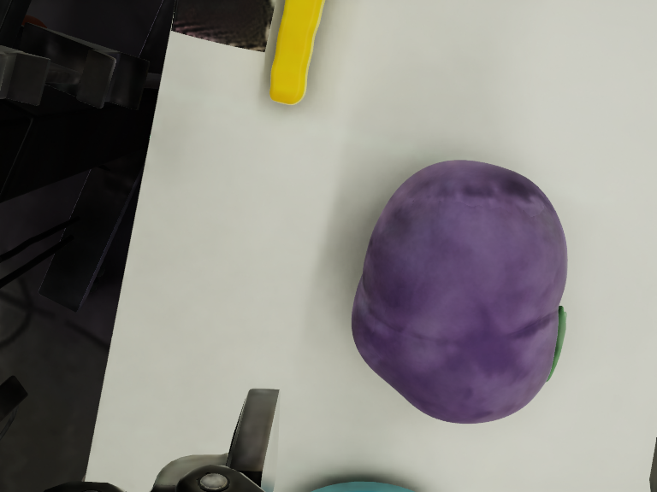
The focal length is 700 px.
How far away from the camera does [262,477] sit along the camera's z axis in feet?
0.401

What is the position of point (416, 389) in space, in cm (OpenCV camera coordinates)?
(2.8, 4.5, 22.1)

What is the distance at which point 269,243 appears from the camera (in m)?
0.266

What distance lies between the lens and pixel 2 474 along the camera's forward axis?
3.905ft

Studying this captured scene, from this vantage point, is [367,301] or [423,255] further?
[367,301]

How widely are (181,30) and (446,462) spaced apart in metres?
0.196

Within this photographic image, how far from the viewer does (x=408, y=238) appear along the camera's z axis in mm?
208

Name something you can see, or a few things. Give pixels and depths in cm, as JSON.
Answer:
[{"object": "yellow french fry", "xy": [292, 41], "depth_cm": 23.6}, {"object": "purple toy eggplant", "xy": [456, 243], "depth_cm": 19.9}]

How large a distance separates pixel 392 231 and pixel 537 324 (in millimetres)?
52

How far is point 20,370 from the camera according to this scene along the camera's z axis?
1.142 meters

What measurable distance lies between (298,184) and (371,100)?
4.1 centimetres

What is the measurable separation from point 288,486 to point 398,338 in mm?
110

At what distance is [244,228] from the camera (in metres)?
0.265

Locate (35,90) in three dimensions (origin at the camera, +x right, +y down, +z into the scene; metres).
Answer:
(-0.096, -0.051, 0.230)

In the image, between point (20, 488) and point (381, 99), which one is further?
point (20, 488)

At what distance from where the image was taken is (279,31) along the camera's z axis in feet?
0.776

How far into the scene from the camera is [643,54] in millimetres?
243

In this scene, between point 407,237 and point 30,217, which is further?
point 30,217
